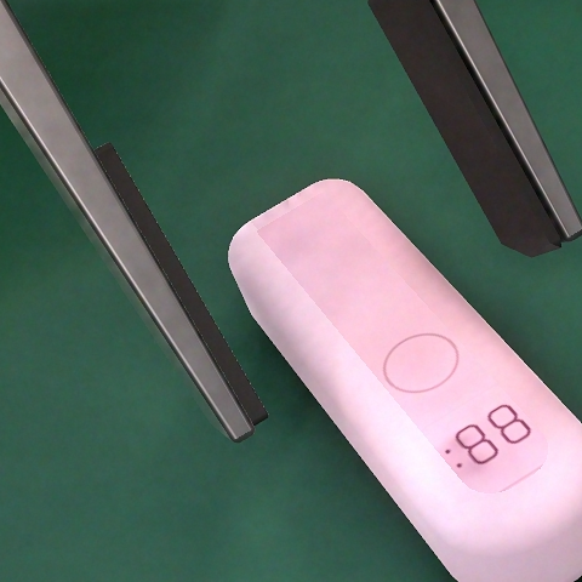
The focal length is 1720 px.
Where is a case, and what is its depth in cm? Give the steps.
Position in the image: (433, 444)
Opposite edges: (352, 446), (498, 334)
Apparent span = √((498 - 352)² + (446 - 334)²) = 184 px
Physical span ≈ 3.2 cm
Distance = focal length · physical span / apparent span = 1720 · 3.2 / 184 = 29.9 cm
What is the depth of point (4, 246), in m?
0.38
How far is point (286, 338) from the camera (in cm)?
30.9
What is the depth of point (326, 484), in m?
0.31
